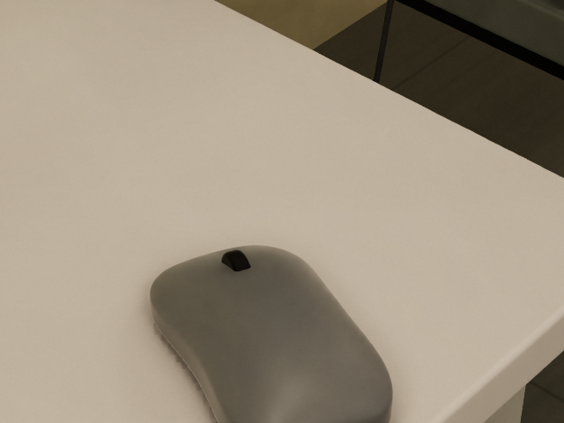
- Of pixel (x=486, y=196) and pixel (x=484, y=105), which is a longer way from the camera? Answer in a sentence.
- It's pixel (x=484, y=105).
- Are the camera and the mouse located at (x=245, y=356) less than 100 cm apart? (yes/no)
- Yes
- How far is pixel (x=219, y=419) from where the picture was taken? Answer in a sentence.
- It's 67.0 cm away.
- For this image, determine the depth of pixel (x=363, y=63). Answer in a sentence.
- That's 214.0 cm.
- Pixel (x=94, y=146) is how far from the camera? Answer in a sentence.
- I'd estimate 81.4 cm.
- Measure how far the mouse located at (x=245, y=356) and pixel (x=484, y=105) are from each other. Tell me briefly.
- About 144.6 cm apart.
- what depth is pixel (x=7, y=326) at
Tell me briefly.
- 72.4 cm, roughly.
